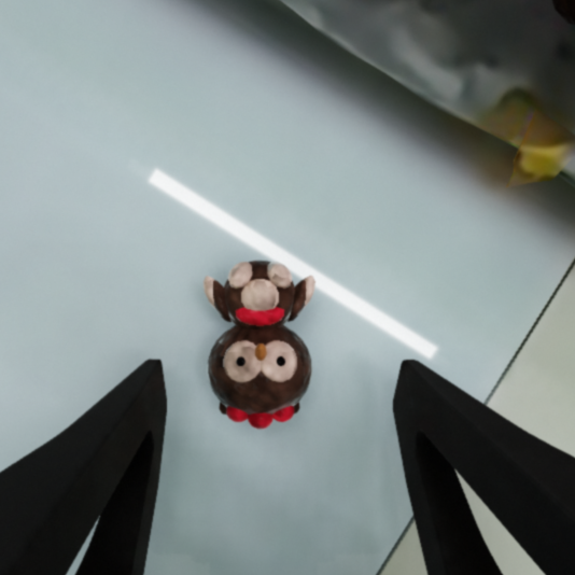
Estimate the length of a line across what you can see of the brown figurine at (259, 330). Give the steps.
True size ≈ 3.7 cm
Opposite edges: (259, 259), (259, 429)
Apparent size = 429 - 259 = 170 px
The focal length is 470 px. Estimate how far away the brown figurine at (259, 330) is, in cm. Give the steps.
Distance from the camera = focal length × true size / apparent size = 470 × 3.7 / 170 = 10.2 cm
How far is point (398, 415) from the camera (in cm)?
10.1
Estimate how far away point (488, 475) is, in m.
0.065
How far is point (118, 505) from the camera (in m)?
0.085
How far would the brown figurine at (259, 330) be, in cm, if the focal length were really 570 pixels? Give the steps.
Distance from the camera = focal length × true size / apparent size = 570 × 3.7 / 170 = 12.4 cm
